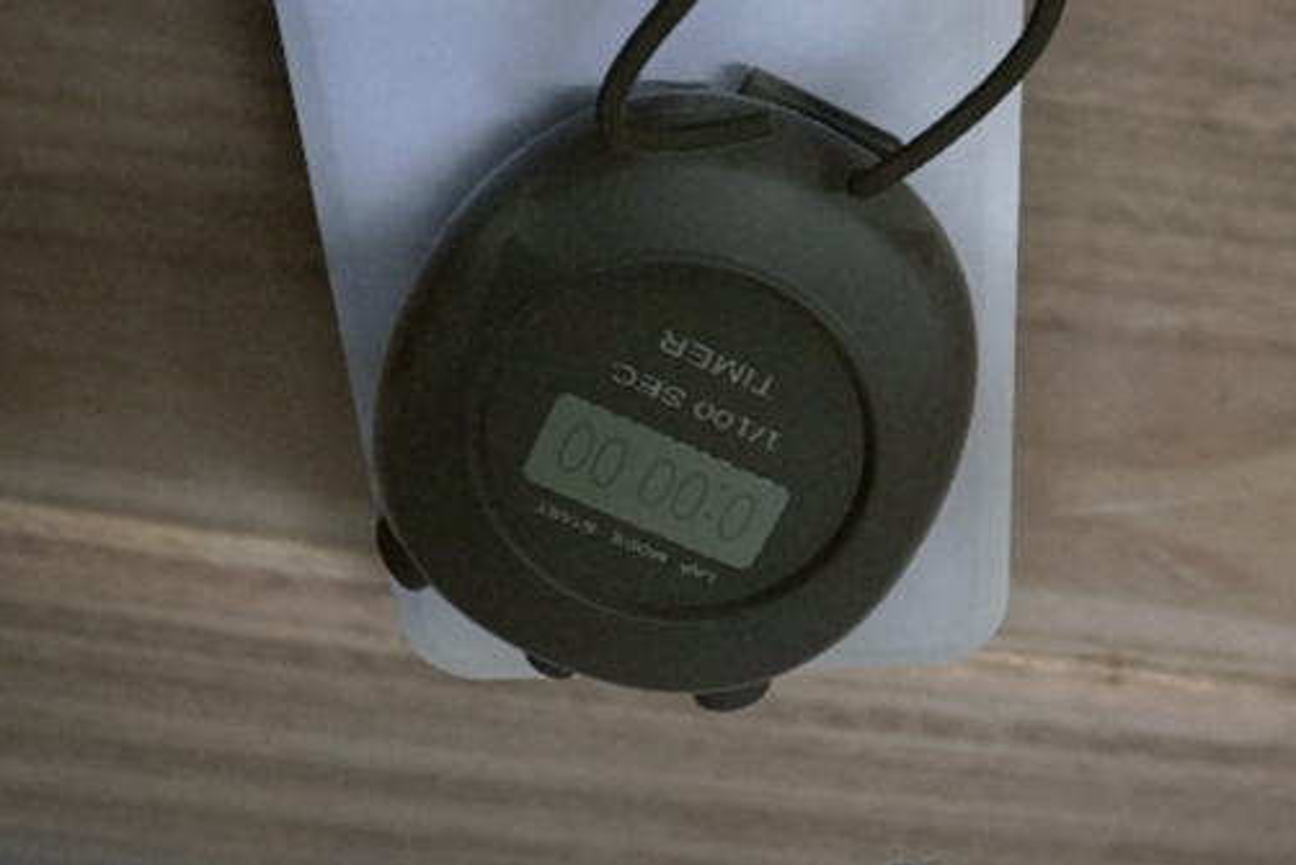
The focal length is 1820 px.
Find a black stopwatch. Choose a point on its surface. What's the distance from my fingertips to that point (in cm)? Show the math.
Where the fingertips would meet: at (497, 841), depth ≈ 8.9 cm
Black stopwatch: at (698, 507), depth ≈ 19.6 cm
Ahead = object depth - fingertip depth = 19.6 - 8.9 = 10.7 cm
Right of the fingertips ≈ 0.4 cm
Down from the fingertips ≈ -2.3 cm
Total distance = √(ahead² + right² + down²) = √(10.7² + 0.4² + (-2.3)²) = 11.0 cm
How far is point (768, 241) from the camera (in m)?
0.180
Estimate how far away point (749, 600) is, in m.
0.203
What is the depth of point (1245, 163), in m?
0.224
